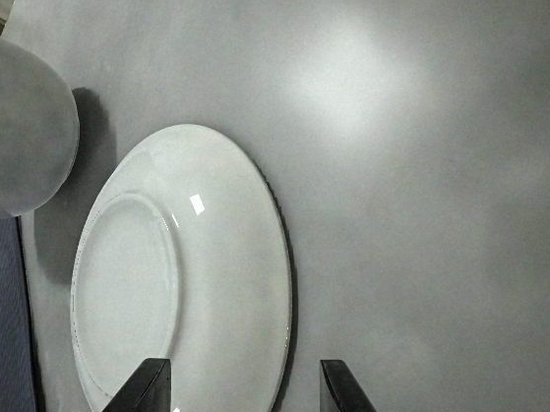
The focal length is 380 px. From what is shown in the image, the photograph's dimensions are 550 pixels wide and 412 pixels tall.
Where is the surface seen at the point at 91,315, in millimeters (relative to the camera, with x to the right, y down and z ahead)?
(-108, 64, 219)

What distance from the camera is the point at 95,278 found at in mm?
222

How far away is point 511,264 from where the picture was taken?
0.115m

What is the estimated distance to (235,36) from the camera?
20.5 centimetres

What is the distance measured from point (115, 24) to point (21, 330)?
28.4cm

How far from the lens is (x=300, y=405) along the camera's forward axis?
153 mm

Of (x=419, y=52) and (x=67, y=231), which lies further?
(x=67, y=231)

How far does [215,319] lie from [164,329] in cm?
3.2

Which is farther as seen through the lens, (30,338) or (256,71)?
(30,338)

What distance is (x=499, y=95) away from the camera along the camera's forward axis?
12.1 centimetres

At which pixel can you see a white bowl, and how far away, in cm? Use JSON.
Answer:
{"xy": [16, 147], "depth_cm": 25.2}

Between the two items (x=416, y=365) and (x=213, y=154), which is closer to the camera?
(x=416, y=365)

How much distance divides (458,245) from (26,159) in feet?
0.905

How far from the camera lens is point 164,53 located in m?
0.248

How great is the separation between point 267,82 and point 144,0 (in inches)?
6.29

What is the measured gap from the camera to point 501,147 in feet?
0.392

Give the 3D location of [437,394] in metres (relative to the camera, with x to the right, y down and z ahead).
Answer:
(0.051, 0.060, 0.123)

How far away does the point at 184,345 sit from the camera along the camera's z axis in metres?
0.167
